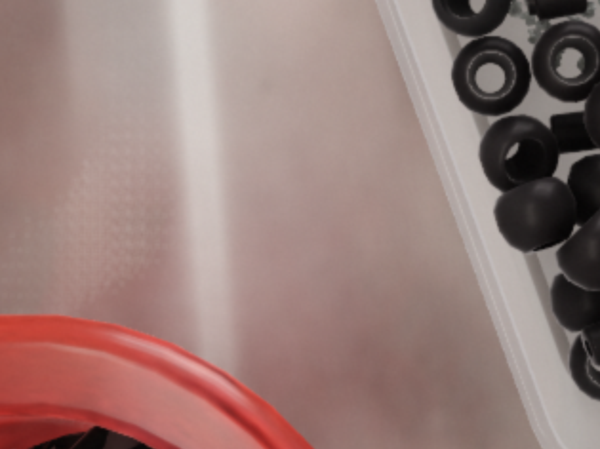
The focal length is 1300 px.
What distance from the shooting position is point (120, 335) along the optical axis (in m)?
0.209

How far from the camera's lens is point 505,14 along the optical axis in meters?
0.279

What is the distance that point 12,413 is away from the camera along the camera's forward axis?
0.691ft

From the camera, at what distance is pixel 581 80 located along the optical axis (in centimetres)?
28.1

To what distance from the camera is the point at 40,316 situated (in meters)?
0.212

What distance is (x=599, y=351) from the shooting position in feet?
0.884

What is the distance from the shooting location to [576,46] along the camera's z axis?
0.927 ft
